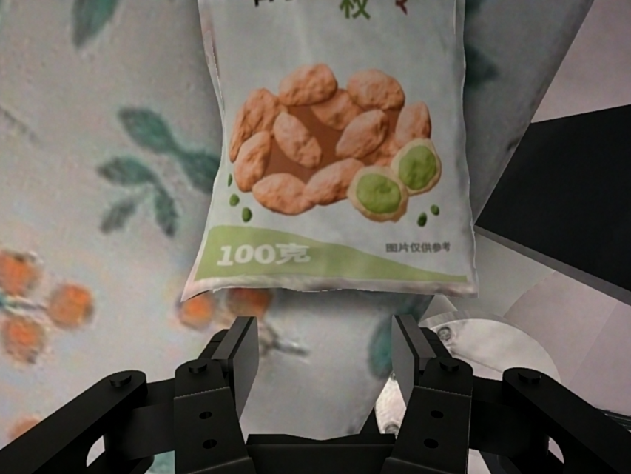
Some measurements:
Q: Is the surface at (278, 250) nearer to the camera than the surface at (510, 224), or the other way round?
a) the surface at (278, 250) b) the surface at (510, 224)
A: a) the surface at (278, 250)
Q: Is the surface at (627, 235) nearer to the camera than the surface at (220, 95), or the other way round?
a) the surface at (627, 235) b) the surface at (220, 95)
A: b) the surface at (220, 95)
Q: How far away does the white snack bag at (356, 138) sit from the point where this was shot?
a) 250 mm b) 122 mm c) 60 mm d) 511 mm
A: b) 122 mm
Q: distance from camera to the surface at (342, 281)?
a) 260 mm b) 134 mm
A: b) 134 mm
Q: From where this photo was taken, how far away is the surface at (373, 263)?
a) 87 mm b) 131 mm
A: b) 131 mm
